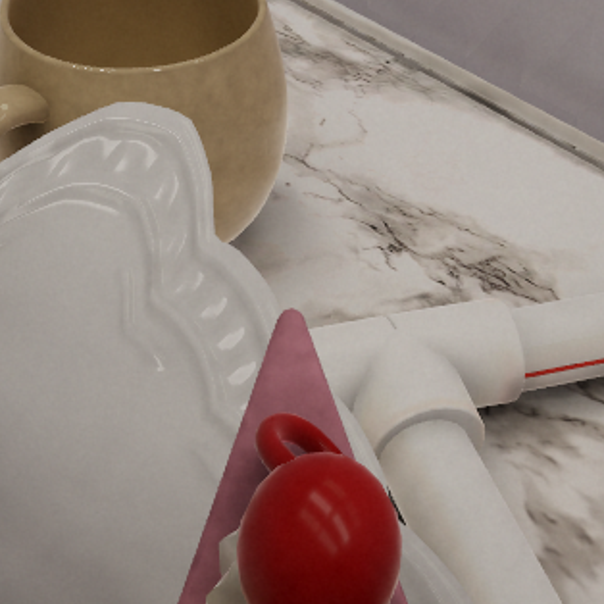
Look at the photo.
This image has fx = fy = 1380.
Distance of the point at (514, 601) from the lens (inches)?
I'd say 13.1 inches.
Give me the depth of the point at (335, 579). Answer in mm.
The depth is 101 millimetres.
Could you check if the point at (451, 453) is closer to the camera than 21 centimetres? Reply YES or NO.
NO.
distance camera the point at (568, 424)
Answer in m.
Approximately 0.425 metres.
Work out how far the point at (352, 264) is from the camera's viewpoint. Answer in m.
Estimated at 0.483 metres.
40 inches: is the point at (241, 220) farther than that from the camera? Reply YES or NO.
NO.
